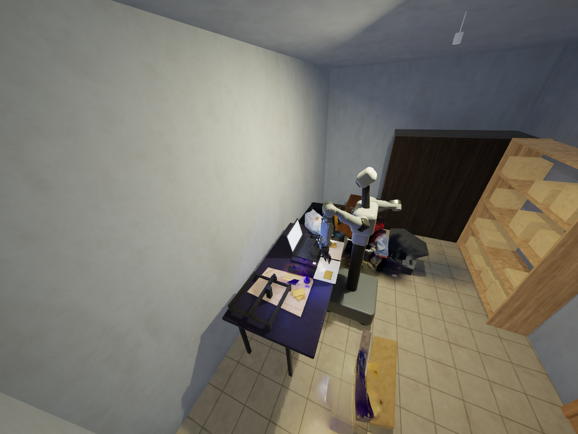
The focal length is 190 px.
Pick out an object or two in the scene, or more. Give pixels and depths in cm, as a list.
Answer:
- white sheet (333, 268): 194.2 cm
- translucent white plastic bag (314, 227): 243.7 cm
- black laptop (308, 246): 219.1 cm

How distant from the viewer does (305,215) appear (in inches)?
106.69

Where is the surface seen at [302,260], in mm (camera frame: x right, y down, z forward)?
(145, 453, 2026)

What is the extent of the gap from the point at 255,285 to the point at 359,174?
4.485ft

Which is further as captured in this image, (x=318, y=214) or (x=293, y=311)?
(x=318, y=214)

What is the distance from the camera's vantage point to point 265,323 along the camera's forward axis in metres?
1.441

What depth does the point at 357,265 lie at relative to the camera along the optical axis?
207.2 cm

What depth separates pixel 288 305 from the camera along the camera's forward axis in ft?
5.315

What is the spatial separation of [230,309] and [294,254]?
0.815 m

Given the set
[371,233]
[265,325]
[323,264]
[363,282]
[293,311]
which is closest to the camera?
[265,325]

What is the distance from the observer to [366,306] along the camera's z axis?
84.21 inches

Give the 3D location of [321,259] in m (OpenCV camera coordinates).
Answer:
(0.345, 0.453, 2.053)

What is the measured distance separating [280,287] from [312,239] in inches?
29.27

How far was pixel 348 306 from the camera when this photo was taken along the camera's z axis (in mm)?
2149

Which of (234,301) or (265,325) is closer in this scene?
(265,325)

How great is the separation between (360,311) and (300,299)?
34.52 inches

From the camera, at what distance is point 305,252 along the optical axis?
6.889ft

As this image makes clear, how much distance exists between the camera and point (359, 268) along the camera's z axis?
82.67 inches
